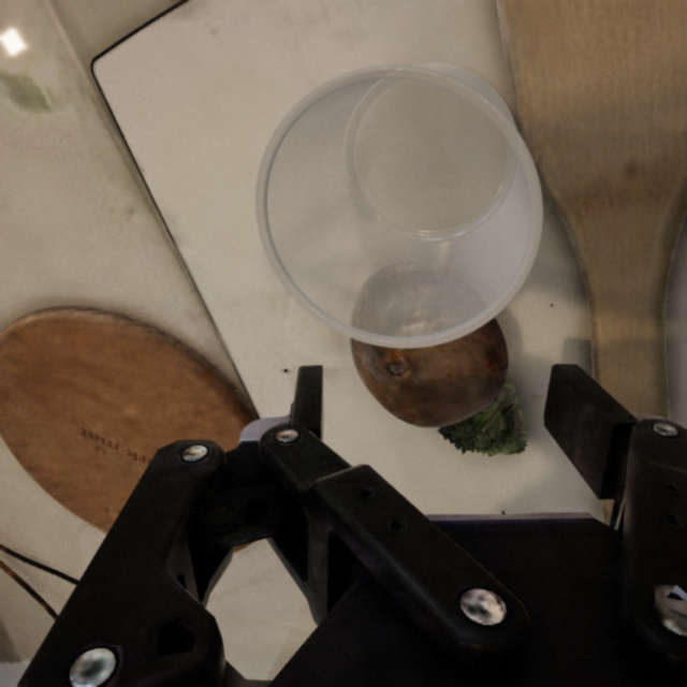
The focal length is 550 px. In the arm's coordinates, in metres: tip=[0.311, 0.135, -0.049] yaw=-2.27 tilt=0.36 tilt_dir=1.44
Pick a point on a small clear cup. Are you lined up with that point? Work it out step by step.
Small clear cup: pixel (407, 223)
Going straight down, the gripper lands at: (444, 332)
Error right in the picture ≈ -0.020 m
Error up in the picture ≈ 0.033 m
Picture right, in the arm's axes = (cos(yaw), sin(yaw)) = (cos(-2.27), sin(-2.27)) = (-0.644, -0.765)
Picture up, in the arm's axes = (-sin(yaw), cos(yaw)) = (0.765, -0.644)
Move = error right × picture right + error up × picture up = -0.020 × (-0.644, -0.765) + 0.033 × (0.765, -0.644) = (0.038, -0.006) m
Goal = tip + move = (0.311, 0.135) + (0.038, -0.006) = (0.349, 0.129) m
Length of the move = √(0.038² + (-0.006)²) = 0.038 m
Lined up (within 0.02 m)? 0.038 ≥ 0.02, so no
